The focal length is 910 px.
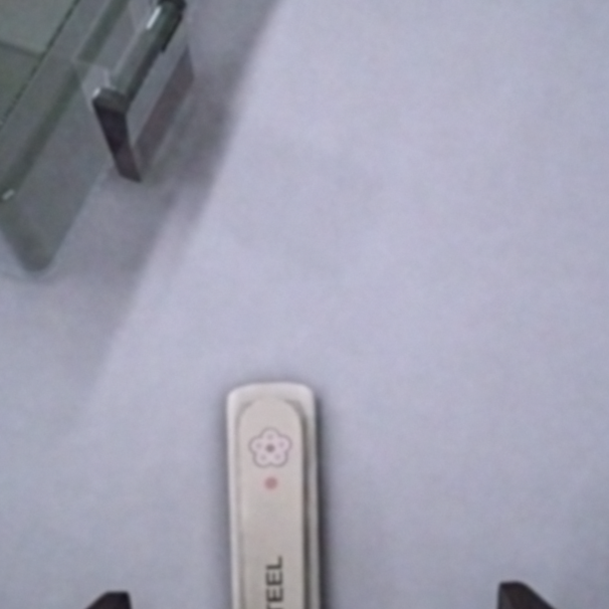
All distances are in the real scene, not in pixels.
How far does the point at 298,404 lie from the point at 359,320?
0.86 inches

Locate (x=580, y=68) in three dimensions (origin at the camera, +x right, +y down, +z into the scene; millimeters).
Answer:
(58, -49, 189)

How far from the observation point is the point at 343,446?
158mm

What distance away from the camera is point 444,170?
7.09 inches

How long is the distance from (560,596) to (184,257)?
8.9 centimetres

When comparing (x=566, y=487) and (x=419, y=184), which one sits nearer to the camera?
(x=566, y=487)

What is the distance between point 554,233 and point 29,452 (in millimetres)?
104

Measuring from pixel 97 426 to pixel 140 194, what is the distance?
0.047 meters

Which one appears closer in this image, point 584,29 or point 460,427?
point 460,427

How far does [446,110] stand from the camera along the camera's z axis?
0.610 feet

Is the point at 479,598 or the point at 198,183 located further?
the point at 198,183

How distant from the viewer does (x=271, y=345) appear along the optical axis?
16.6 centimetres

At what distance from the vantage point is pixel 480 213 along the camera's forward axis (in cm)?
17.6

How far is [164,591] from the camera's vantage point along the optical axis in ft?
0.489

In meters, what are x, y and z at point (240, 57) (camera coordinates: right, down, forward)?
(-0.014, -0.052, 0.192)

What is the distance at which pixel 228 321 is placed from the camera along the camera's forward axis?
168 mm

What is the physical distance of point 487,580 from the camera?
0.149 m
